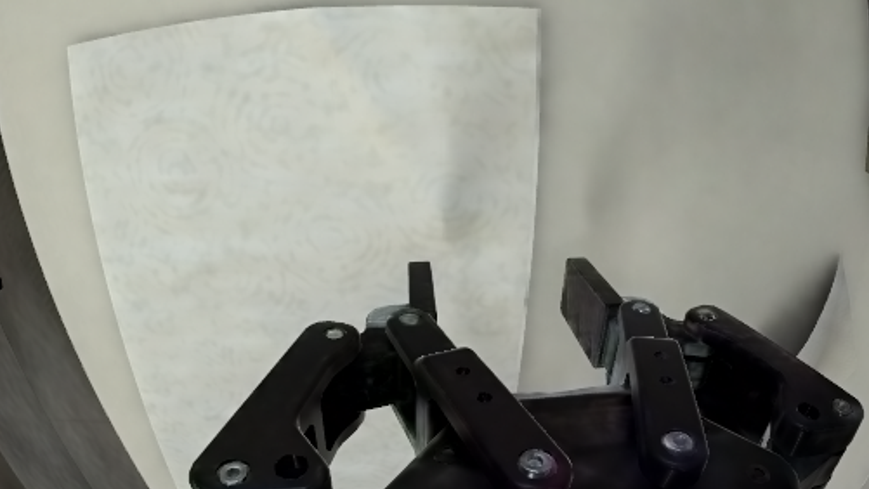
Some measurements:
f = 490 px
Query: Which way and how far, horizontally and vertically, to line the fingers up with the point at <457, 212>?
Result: 12 millimetres to the left; 19 millimetres up
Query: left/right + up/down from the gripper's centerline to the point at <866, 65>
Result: 207 millimetres to the right; 104 millimetres up
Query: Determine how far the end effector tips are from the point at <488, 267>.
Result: 23 millimetres
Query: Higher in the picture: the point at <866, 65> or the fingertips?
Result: the point at <866, 65>
